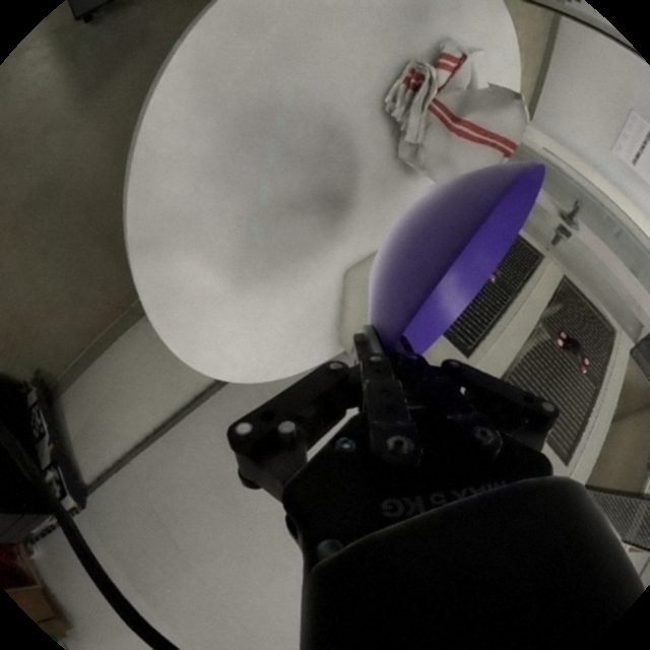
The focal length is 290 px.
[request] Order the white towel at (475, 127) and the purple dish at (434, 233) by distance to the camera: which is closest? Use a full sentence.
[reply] For the white towel at (475, 127) versus the purple dish at (434, 233), closer to the camera is the purple dish.
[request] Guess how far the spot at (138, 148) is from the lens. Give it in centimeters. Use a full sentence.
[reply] The spot at (138, 148) has a depth from the camera of 15cm.
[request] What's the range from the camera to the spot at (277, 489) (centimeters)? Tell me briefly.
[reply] The camera is separated from the spot at (277, 489) by 7cm.
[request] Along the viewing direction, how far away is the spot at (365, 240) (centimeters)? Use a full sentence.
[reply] The camera sees the spot at (365, 240) at a depth of 46cm.
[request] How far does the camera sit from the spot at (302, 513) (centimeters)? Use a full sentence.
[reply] The camera sees the spot at (302, 513) at a depth of 6cm.
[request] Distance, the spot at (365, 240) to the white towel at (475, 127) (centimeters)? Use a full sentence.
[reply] The actual distance between the spot at (365, 240) and the white towel at (475, 127) is close to 26cm.
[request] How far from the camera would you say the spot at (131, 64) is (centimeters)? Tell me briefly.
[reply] From the lens, the spot at (131, 64) is about 42cm away.
